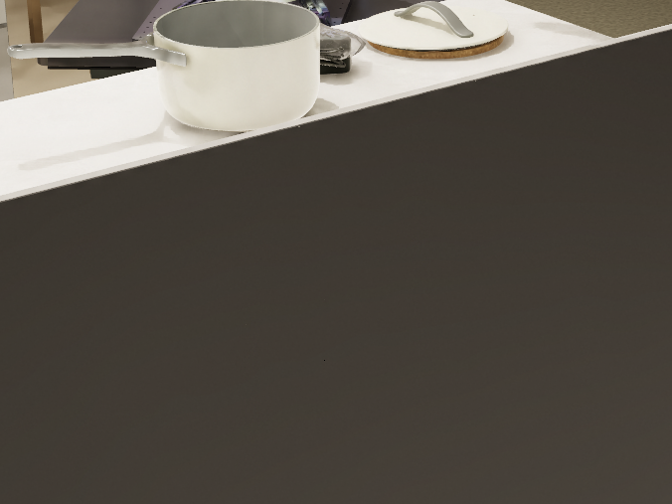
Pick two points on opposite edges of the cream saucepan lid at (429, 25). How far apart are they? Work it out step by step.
True span ~ 20.2 cm
Edge pixels: (359, 25), (508, 25)
Apparent span = 508 - 359 = 149 px
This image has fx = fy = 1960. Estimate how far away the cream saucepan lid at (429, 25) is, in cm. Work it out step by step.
Distance = focal length * true span / apparent span = 1960 * 20.2 / 149 = 265.7 cm
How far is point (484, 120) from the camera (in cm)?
204.1
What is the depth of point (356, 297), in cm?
202.0
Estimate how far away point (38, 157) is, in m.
2.262
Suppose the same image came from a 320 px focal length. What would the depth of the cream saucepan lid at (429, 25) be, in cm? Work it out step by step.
Distance = focal length * true span / apparent span = 320 * 20.2 / 149 = 43.4 cm
